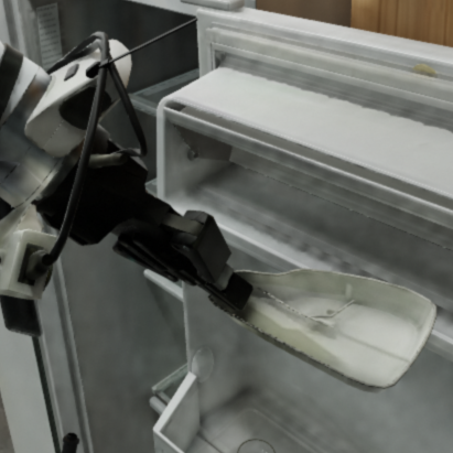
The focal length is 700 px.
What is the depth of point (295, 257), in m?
0.605
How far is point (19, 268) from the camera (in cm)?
38.7
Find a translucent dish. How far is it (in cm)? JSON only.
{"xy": [308, 302], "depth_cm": 53.2}
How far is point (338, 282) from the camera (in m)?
0.520
